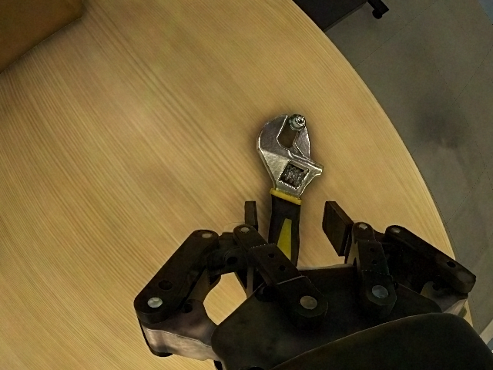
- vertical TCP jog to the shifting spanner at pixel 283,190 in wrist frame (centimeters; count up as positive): 0.6
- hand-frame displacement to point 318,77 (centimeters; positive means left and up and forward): -3.3, 9.7, 5.8
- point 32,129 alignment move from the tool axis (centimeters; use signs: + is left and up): 25.3, 6.6
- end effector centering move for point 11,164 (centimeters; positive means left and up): 29.6, 3.2
